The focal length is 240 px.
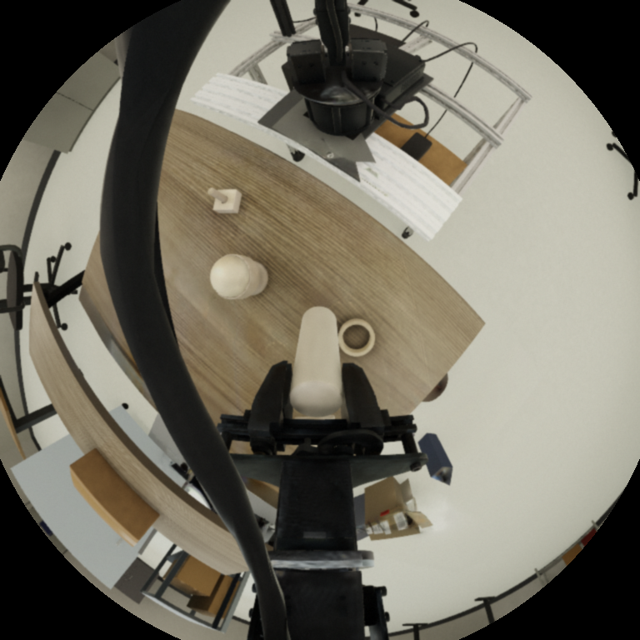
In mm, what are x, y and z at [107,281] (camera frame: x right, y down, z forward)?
(-19, -3, 15)

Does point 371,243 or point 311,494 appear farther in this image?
point 371,243

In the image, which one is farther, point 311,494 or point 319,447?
point 319,447

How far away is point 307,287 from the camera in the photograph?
0.918ft

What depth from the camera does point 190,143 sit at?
0.27m

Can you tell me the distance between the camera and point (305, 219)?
269mm

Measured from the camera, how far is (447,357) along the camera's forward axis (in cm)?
26.9

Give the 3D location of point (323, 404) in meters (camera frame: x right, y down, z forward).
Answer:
(0.002, 0.046, 0.125)

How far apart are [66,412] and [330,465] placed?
0.49 meters

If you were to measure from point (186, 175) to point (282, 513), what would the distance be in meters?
0.41

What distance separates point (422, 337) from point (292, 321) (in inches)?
6.23

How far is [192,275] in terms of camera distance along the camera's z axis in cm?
29.7

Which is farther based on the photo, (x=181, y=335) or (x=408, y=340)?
(x=181, y=335)

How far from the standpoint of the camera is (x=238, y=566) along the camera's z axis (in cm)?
22.0

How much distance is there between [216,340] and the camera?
305mm

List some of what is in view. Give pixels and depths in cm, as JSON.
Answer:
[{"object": "cardboard box", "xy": [119, 500], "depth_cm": 18.9}, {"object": "light wooden ring", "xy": [357, 353], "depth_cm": 26.6}, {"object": "tall thick wooden cylinder", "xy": [318, 332], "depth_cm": 16.0}, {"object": "wooden ball", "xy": [228, 268], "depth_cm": 21.0}, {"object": "wooden cube", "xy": [221, 207], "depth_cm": 26.1}, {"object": "wooden egg cup", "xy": [255, 272], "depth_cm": 23.7}]

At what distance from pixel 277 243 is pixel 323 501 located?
10.43 inches

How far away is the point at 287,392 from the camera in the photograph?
0.396ft
